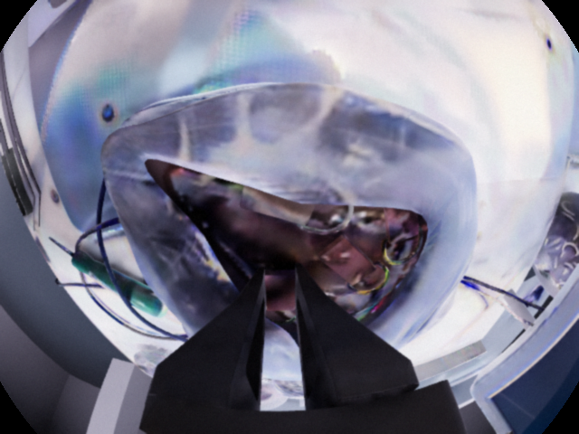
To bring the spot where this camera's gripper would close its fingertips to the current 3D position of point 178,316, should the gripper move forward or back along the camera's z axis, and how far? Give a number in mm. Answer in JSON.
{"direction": "back", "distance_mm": 20}

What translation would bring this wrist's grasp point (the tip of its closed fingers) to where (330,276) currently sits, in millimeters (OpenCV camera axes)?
(26, 2, 4)

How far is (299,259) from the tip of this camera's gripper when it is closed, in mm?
13

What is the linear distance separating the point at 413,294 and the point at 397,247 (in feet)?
0.113

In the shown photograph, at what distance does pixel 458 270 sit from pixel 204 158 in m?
0.098

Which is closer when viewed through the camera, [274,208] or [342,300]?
[274,208]

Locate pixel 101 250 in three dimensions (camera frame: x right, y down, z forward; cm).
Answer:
(-11.5, 2.0, 10.6)

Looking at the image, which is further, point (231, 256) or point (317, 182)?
point (231, 256)

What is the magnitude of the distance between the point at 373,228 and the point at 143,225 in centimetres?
10.0

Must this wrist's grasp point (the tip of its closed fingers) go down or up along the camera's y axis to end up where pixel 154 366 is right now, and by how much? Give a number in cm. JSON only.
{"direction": "down", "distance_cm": 13.6}

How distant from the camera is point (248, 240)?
0.104 meters

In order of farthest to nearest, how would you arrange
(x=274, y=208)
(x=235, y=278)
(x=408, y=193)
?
(x=235, y=278) → (x=274, y=208) → (x=408, y=193)

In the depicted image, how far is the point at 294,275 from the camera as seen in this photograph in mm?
107

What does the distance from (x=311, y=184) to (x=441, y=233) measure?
0.046 m

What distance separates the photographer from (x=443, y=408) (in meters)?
0.029

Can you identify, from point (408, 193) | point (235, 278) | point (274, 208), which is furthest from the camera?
point (235, 278)

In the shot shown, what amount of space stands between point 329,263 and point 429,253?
4.8cm

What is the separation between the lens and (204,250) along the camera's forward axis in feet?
0.298

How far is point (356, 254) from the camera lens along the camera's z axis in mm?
104

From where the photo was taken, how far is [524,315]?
15.2 centimetres

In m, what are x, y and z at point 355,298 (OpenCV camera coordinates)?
(0.040, 0.049, 0.129)

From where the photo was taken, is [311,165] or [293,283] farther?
[293,283]

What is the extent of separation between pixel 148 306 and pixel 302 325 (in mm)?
116

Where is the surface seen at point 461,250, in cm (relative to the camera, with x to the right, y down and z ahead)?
(5.8, 1.1, 6.2)

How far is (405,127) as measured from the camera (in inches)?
2.00

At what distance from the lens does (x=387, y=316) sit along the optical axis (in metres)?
0.090

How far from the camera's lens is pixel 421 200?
0.062 meters
